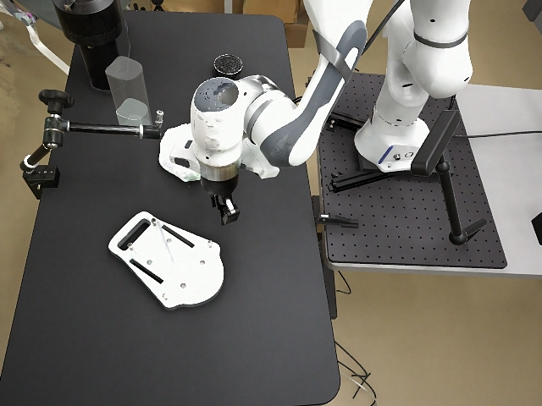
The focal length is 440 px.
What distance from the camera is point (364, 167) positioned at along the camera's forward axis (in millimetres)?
1192

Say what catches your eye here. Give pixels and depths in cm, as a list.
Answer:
- white board (182,283): 100.0 cm
- black round perforated dish (228,62): 138.7 cm

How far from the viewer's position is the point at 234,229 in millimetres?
1110

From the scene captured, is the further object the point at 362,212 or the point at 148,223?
the point at 362,212

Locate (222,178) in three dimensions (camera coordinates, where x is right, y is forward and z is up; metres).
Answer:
(-0.088, 0.792, 0.045)

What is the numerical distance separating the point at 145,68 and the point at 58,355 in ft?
2.88

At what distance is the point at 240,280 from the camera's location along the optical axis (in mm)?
1040

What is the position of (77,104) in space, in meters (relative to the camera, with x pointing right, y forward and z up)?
(-0.563, 1.277, 0.287)

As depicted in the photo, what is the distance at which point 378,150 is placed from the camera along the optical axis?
1170 mm

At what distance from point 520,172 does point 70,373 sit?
1.31 metres

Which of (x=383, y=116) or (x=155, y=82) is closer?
(x=383, y=116)

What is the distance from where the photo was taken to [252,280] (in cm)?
104.3

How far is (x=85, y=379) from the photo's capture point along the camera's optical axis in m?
0.89

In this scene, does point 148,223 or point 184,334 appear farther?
point 148,223

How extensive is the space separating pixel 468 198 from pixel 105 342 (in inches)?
39.59

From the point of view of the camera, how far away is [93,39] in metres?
1.10

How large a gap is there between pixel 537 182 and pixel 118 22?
1266 millimetres

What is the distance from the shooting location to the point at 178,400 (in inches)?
35.07
